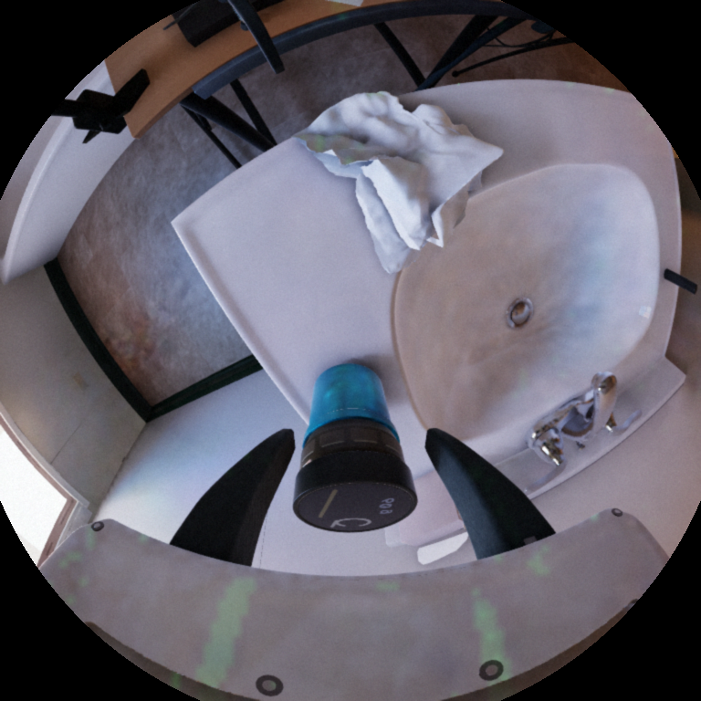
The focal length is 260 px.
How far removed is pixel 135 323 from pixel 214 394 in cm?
59.7

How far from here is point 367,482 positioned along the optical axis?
0.121 metres

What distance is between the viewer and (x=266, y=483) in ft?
0.345

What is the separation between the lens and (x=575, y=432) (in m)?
0.247

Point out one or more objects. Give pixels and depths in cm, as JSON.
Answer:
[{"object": "faucet", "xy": [601, 381], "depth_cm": 18.3}, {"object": "white tissue", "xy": [381, 147], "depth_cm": 12.7}]

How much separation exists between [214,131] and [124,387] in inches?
57.91

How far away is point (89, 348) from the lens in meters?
1.010

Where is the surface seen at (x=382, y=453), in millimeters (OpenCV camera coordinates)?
(19, 60, 144)

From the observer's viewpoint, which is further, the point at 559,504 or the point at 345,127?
the point at 559,504

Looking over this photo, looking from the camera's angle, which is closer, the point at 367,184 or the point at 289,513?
the point at 367,184

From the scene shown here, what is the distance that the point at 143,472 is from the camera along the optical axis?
2.668ft

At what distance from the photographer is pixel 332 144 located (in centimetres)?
12.6

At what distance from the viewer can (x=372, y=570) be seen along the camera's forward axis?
299mm

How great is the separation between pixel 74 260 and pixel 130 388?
865 mm

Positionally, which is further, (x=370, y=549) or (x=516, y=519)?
(x=370, y=549)

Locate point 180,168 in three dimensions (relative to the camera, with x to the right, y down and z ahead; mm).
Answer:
(-672, -718, 705)

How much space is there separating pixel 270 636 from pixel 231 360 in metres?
1.249

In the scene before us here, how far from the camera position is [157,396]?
50.67 inches
